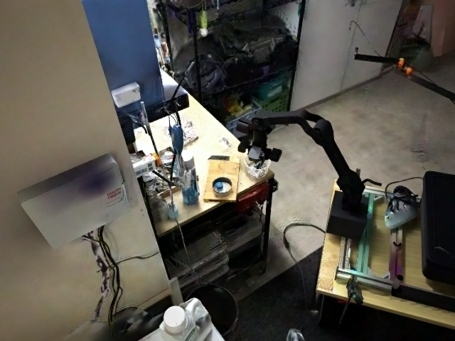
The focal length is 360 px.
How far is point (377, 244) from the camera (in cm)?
155.7
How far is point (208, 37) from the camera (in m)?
2.886
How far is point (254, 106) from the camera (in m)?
3.058
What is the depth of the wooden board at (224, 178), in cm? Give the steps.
Actual span ≈ 13.9 cm
Edges: (207, 177), (238, 180)
Span in the image = √((238 − 207)² + (180 − 177)²) = 31 px
Depth = focal length × actual span / span in the image = 360 × 13.9 / 31 = 161.4 cm
